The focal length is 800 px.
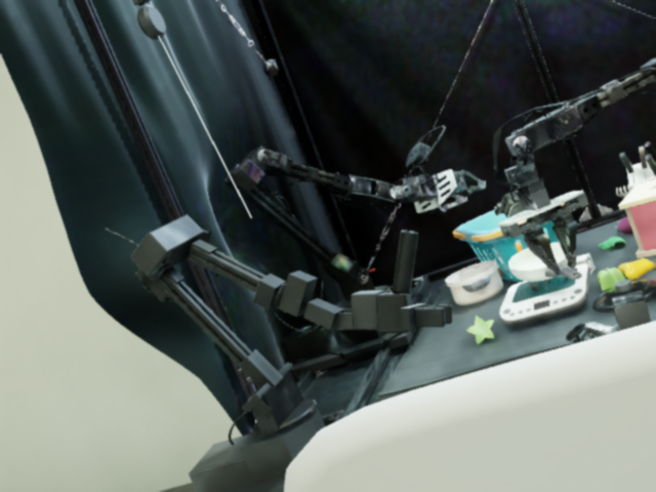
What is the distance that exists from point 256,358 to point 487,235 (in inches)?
26.71

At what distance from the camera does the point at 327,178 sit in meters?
1.587

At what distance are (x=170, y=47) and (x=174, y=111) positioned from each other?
18.9cm

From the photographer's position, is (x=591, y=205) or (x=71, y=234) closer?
(x=71, y=234)

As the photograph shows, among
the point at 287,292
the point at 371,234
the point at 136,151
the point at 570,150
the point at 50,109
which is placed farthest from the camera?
the point at 371,234

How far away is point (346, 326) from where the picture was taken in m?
1.039

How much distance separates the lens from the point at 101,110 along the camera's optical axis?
50.05 inches

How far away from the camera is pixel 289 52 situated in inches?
78.16

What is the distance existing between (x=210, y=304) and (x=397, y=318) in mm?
432

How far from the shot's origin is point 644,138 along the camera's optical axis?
1.813 metres

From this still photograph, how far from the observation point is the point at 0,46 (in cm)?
112.1

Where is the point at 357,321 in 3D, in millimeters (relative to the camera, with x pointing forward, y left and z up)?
(1036, -38, -98)

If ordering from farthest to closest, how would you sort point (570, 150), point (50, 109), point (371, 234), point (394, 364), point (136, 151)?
point (371, 234)
point (570, 150)
point (394, 364)
point (136, 151)
point (50, 109)

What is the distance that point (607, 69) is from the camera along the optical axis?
1.799 meters

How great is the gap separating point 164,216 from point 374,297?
1.526ft

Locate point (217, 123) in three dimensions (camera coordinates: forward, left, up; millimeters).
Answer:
(1639, 227, 252)

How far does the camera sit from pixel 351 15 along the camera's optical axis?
192.4 cm

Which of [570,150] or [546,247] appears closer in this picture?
[546,247]

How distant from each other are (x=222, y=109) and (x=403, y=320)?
0.850 m

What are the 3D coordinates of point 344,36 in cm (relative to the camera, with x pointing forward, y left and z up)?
(193.9, -4.1, 51.1)

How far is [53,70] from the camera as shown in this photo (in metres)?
1.210

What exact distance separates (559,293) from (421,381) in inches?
11.32
